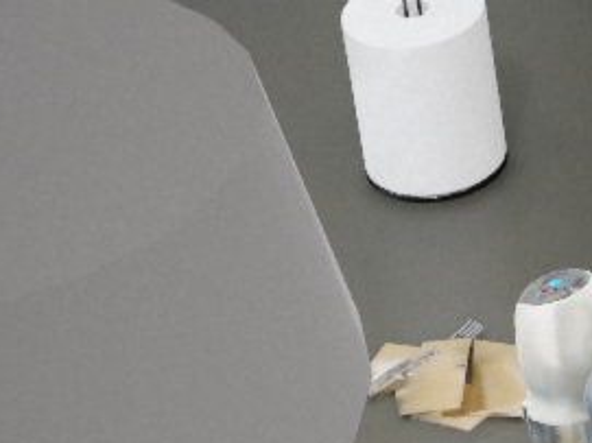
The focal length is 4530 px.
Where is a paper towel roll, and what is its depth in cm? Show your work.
Pixel: (437, 57)
Opposite edges: (356, 103), (495, 82)
Apparent size = sqrt((495 - 356)^2 + (103 - 82)^2) = 141 px
Actual size ≈ 16.3 cm
Depth = focal length * actual size / apparent size = 4530 * 16.3 / 141 = 523.7 cm
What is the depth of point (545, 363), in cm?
426.2
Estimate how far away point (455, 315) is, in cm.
509.2
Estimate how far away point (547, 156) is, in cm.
533.7
